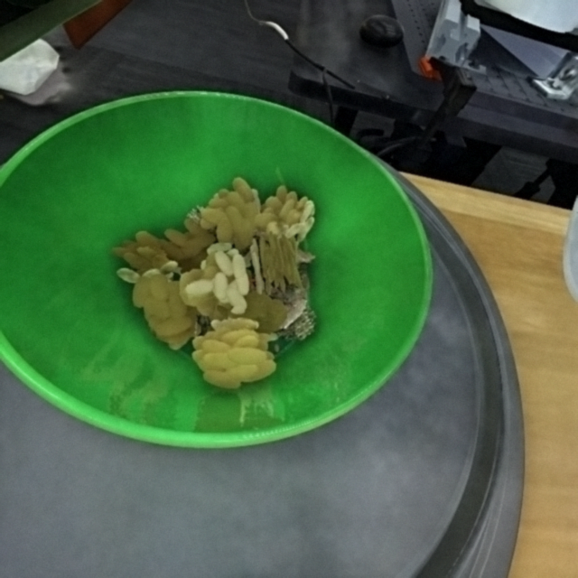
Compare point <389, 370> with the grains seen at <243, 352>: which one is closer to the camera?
point <389, 370>
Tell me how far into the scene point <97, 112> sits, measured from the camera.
approximately 120 millimeters
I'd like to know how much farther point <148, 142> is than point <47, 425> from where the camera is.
approximately 21 millimeters
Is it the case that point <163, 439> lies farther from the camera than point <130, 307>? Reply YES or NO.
NO
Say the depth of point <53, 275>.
approximately 106 millimeters
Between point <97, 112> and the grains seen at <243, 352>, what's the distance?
approximately 118 millimeters
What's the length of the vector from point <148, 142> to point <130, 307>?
approximately 82 millimeters
